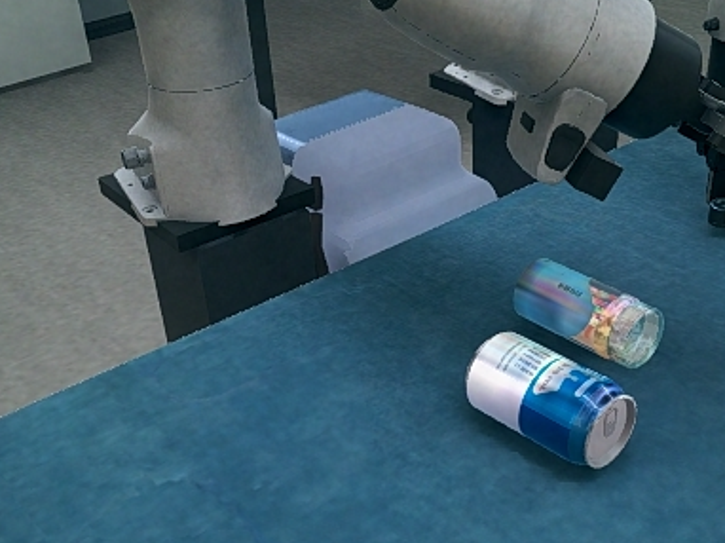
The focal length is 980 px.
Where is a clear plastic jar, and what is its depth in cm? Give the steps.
Position in the image: (562, 293)
Edge pixels: (557, 333), (586, 275)
Apparent span = √((586 - 557)² + (333 - 275)²) = 65 px
Physical span ≈ 5.3 cm
Distance = focal length · physical span / apparent span = 980 · 5.3 / 65 = 79.9 cm
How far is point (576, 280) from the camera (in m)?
0.809
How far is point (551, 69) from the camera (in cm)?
60.9
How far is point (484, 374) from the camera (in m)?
0.716
